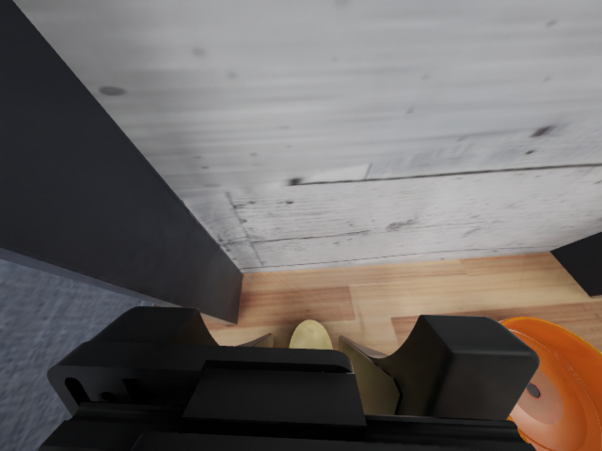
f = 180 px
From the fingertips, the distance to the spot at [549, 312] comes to 218 mm.
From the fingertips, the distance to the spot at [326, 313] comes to 30 mm.
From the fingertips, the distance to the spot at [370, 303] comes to 67 mm.
